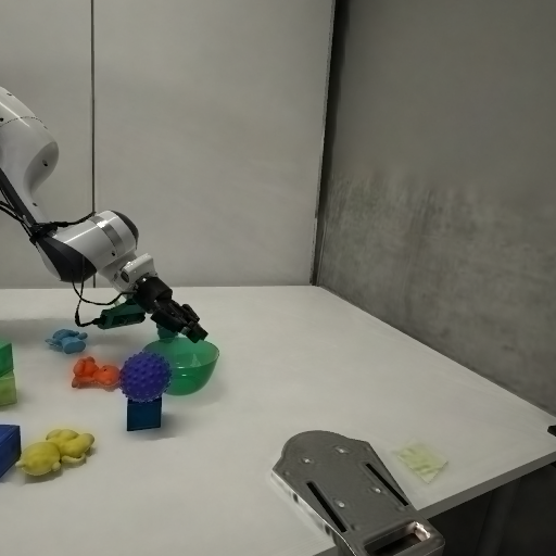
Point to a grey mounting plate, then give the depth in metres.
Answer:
[325, 470], 0.619 metres

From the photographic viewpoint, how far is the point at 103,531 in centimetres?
51.6

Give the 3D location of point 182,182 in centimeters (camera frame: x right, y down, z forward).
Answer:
(-33.1, -34.1, 149.3)

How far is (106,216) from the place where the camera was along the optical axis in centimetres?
86.3

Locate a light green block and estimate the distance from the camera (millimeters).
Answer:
(0, 397), 749 millimeters

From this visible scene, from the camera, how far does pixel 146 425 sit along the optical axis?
0.717 meters

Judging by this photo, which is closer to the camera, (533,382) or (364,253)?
(533,382)

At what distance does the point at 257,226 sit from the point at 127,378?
1.061 m

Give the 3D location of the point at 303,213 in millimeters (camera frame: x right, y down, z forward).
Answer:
(119, -277, 1724)

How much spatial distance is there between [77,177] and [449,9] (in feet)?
4.129

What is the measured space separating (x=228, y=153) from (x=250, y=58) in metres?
0.340

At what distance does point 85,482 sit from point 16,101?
2.407 ft

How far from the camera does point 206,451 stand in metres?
0.675

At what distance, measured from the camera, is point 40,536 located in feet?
1.658

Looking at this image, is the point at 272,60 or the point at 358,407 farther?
the point at 272,60

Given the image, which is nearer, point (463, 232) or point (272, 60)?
point (463, 232)

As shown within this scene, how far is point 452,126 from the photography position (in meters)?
1.156

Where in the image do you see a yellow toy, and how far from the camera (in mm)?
(36, 458), 587 mm

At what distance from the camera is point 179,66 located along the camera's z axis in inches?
54.73

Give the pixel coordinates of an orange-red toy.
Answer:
(91,371)

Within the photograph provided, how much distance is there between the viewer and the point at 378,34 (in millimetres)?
1467

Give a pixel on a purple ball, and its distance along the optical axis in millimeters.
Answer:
(142, 379), 671 millimeters
